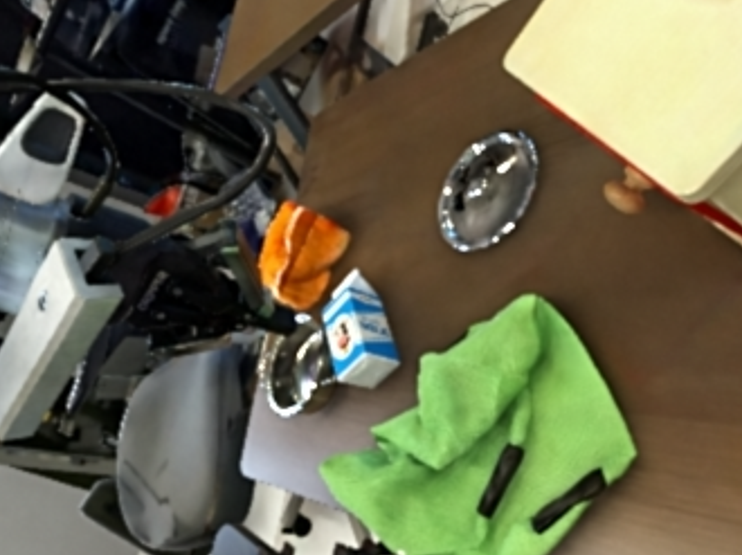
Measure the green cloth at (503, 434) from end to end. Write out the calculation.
Real size ≈ 18.8 cm
Edge pixels: (391, 550), (586, 350)
Apparent size = sqrt((586 - 391)^2 + (550 - 350)^2) = 279 px
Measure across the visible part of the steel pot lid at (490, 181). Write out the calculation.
Real size ≈ 9.6 cm
Edge pixels: (458, 247), (516, 131)
Apparent size = sqrt((516 - 458)^2 + (247 - 131)^2) = 130 px
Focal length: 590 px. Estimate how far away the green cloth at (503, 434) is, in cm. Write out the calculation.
Distance = focal length * real size / apparent size = 590 * 18.8 / 279 = 39.8 cm
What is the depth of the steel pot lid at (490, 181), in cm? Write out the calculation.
Distance = focal length * real size / apparent size = 590 * 9.6 / 130 = 43.6 cm
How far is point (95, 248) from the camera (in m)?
0.26
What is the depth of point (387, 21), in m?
2.08
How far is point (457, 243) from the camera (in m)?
0.47
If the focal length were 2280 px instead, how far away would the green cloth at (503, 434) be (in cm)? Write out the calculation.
Distance = focal length * real size / apparent size = 2280 * 18.8 / 279 = 153.6 cm
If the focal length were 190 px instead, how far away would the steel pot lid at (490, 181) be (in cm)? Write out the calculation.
Distance = focal length * real size / apparent size = 190 * 9.6 / 130 = 14.0 cm
